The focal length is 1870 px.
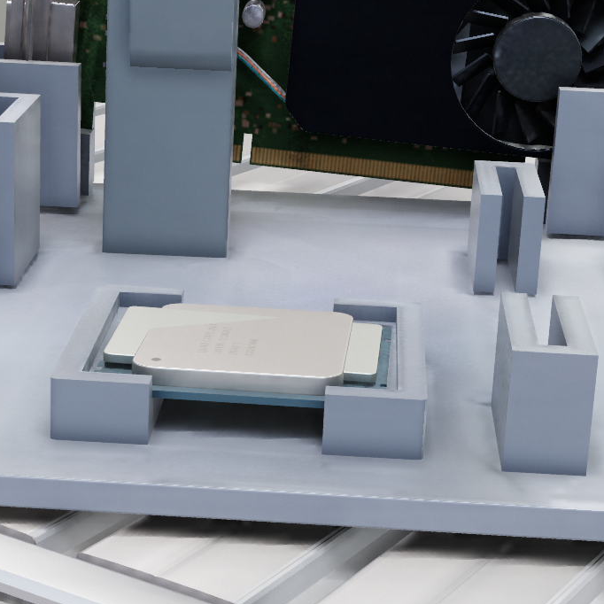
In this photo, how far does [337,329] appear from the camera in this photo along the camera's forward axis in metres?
0.35

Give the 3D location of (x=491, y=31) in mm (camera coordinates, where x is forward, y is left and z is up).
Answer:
(478, -48, 69)

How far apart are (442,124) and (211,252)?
73 mm

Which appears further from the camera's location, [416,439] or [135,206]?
[135,206]

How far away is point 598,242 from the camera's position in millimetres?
478

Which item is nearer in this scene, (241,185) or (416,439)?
(416,439)

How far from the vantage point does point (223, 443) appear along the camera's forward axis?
328mm

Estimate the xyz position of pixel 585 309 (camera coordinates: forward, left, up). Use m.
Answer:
(0.418, -0.063, -0.002)

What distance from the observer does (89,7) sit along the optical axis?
485mm

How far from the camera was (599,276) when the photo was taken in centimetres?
44.5

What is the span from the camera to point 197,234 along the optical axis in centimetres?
44.6

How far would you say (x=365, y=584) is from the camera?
0.30 metres

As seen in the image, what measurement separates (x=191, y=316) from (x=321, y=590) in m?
0.07

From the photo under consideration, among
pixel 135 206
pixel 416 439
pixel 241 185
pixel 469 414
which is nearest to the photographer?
pixel 416 439

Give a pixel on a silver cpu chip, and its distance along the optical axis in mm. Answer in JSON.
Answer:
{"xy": [150, 344], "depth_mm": 341}

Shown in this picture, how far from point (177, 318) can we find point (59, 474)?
0.06 m

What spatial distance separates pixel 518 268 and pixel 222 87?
0.08 metres

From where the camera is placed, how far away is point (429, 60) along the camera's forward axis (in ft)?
1.55
